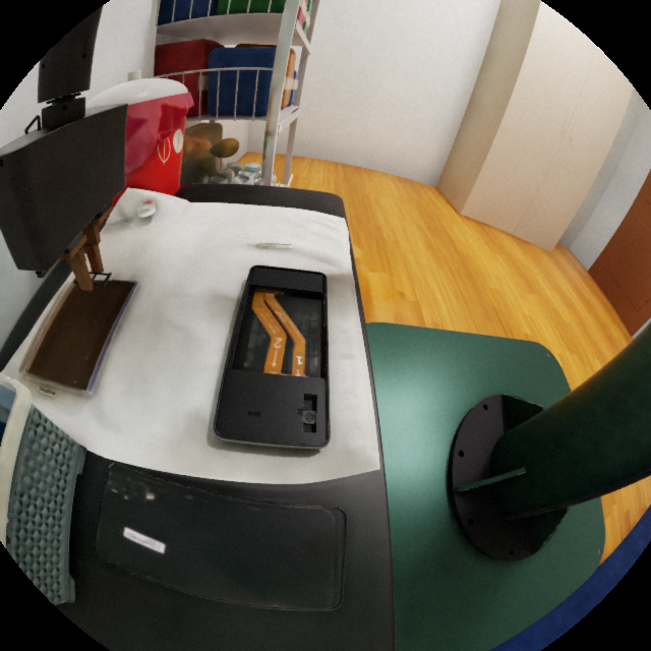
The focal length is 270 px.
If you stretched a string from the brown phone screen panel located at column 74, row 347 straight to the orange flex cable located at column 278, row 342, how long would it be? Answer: 20.6 cm
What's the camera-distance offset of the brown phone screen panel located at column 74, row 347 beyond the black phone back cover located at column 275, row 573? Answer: 5.9 cm
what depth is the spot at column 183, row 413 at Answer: 17.9 cm
